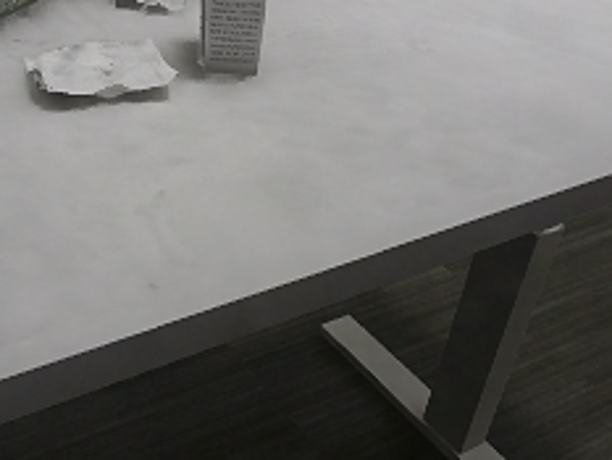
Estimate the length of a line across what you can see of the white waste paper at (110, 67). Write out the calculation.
Physical size ≈ 8.6 cm
Endpoints: (37, 81), (162, 58)
Apparent size = √((162 − 37)² + (81 − 58)²) = 127 px
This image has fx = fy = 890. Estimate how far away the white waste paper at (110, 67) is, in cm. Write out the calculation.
Depth = focal length × physical size ÷ apparent size = 890 × 8.6 ÷ 127 = 60.3 cm
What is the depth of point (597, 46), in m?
0.696
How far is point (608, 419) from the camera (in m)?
1.403
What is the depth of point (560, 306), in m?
1.637
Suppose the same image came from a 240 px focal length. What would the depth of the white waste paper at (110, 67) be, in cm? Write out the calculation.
Depth = focal length × physical size ÷ apparent size = 240 × 8.6 ÷ 127 = 16.3 cm
